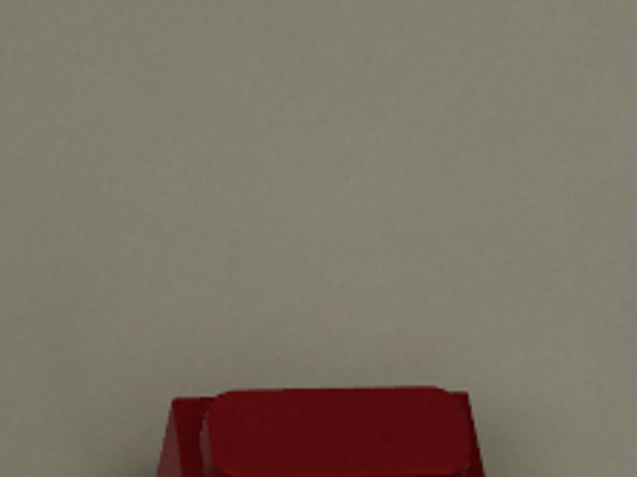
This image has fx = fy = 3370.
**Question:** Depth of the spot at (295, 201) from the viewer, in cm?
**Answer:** It's 39.7 cm away.

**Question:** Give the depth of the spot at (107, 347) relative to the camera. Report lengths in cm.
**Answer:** Roughly 37.9 cm from the viewpoint.

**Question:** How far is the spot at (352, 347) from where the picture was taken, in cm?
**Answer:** It's 38.4 cm away.

